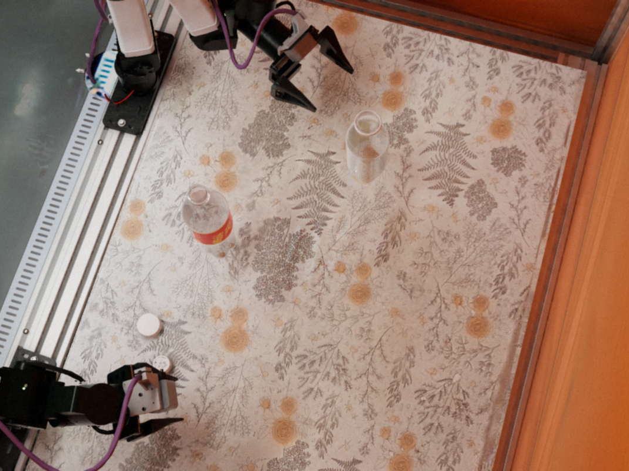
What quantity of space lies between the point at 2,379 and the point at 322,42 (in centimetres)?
74.5

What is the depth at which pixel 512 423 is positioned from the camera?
1.673 m

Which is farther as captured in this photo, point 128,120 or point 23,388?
point 128,120

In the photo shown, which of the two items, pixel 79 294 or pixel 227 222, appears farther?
pixel 79 294

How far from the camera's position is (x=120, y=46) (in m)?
1.679

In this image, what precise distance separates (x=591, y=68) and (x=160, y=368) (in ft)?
3.025

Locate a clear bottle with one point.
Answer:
[362,141]

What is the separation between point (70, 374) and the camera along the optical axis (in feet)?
4.730

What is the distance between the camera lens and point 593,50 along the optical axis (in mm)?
1899

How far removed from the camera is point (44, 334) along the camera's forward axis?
172.9 centimetres

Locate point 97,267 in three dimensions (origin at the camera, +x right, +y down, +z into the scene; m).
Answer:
(-0.365, 0.054, 1.755)

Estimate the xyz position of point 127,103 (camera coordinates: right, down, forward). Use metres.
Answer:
(-0.328, -0.232, 1.829)

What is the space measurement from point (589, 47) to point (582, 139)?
7.48 inches

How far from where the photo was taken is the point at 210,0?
1.632 metres

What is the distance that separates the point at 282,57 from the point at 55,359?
24.37 inches

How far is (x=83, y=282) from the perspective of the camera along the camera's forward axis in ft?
5.752

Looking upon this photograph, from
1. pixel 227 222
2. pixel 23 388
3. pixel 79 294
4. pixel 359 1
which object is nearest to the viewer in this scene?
pixel 23 388

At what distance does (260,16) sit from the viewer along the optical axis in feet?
5.460
